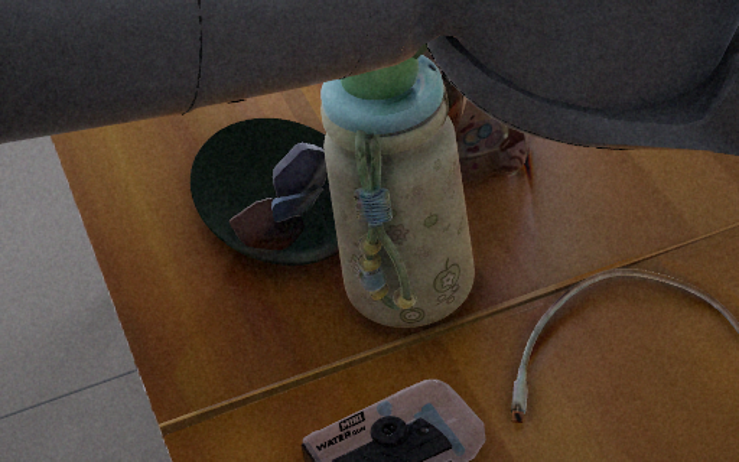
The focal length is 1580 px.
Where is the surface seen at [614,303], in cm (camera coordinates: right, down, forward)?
(15.1, 4.5, 97.6)

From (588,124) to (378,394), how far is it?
1.574ft

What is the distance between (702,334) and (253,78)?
1.853ft

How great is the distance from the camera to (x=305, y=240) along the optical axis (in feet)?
3.434

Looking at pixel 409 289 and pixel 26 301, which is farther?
pixel 26 301

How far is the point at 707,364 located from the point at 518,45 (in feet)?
1.647

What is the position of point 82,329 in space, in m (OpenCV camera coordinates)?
(-0.383, 0.132, 2.113)

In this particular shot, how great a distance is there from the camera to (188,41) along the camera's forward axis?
0.421 m

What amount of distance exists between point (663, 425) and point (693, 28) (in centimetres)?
47.6

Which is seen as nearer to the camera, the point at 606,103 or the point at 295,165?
the point at 606,103

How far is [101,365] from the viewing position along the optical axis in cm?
205.8

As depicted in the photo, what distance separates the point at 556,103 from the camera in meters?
0.484

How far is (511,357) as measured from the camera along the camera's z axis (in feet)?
3.127

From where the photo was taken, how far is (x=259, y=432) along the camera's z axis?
933mm

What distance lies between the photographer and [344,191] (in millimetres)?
914

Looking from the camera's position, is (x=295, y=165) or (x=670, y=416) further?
(x=295, y=165)

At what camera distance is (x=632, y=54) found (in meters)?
0.463

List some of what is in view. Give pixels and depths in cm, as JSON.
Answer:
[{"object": "white charging cable", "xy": [521, 390], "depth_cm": 92.2}, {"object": "cream flask", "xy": [423, 227], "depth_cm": 92.0}]
